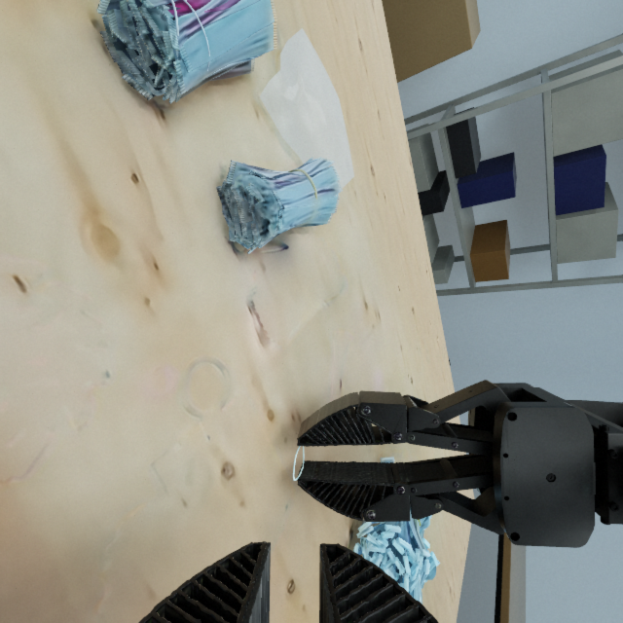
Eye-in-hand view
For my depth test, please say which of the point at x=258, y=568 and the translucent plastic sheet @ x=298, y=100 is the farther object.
the translucent plastic sheet @ x=298, y=100
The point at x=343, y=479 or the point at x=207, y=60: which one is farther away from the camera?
the point at x=343, y=479
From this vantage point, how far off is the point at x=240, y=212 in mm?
186 millimetres
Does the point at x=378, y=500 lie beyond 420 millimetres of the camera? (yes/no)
no
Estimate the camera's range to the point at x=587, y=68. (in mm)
1264 millimetres
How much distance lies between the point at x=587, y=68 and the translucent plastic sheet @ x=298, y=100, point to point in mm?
1661 millimetres
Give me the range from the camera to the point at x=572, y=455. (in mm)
183 millimetres
